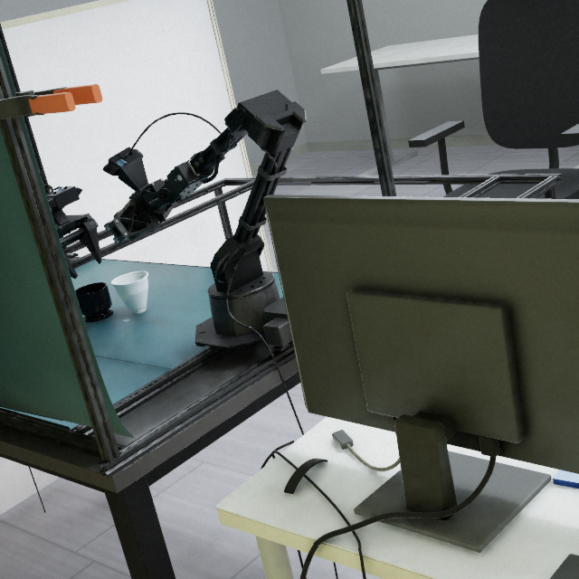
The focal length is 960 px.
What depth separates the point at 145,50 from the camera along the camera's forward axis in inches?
122.50

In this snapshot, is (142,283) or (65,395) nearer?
(65,395)

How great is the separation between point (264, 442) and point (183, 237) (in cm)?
77.6

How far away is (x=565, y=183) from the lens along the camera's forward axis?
3247 mm

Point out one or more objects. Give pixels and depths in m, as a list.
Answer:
- black cable [318,540]: 1.154 m
- curled black strip [292,482]: 1.285 m
- white cup [133,282]: 2.013 m

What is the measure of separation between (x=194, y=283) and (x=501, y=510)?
1.187m

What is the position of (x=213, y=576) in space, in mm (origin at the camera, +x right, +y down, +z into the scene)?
(-187, 709, 2373)

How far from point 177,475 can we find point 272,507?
1.698 m

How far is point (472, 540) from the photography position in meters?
1.085

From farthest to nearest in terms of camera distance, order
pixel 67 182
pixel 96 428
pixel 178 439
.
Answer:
pixel 67 182 > pixel 178 439 > pixel 96 428

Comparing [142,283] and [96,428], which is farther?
[142,283]

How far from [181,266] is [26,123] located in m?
0.638

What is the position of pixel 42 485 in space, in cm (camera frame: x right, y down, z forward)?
(-75.4, 59.9, 293.8)

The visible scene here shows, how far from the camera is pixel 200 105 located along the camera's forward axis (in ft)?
10.833

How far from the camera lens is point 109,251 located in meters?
2.616

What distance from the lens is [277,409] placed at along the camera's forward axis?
3184 millimetres

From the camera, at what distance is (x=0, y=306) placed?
1.501 metres

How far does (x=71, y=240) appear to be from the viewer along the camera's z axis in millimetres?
2140
